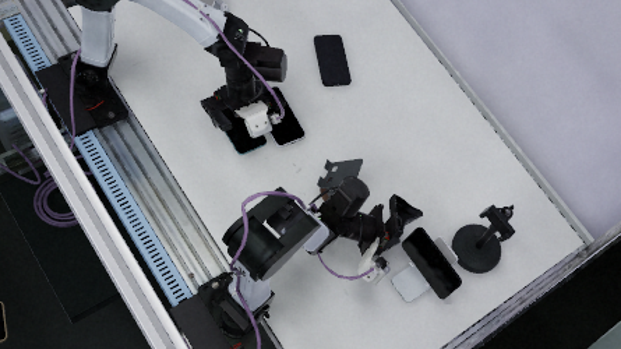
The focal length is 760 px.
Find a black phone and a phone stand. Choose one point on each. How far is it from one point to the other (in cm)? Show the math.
Black phone: pixel (434, 277), depth: about 156.6 cm
Phone stand: pixel (410, 286), depth: about 160.7 cm
Gap in the image plane: about 5.7 cm
Depth gap = 160.7 - 156.6 = 4.1 cm
Total distance = sqrt(gap in the image plane^2 + depth gap^2) = sqrt(5.7^2 + 4.1^2) = 7.0 cm
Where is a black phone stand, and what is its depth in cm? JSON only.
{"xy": [468, 243], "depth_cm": 167.9}
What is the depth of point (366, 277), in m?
1.464
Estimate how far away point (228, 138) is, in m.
1.684
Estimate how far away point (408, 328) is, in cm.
156.9
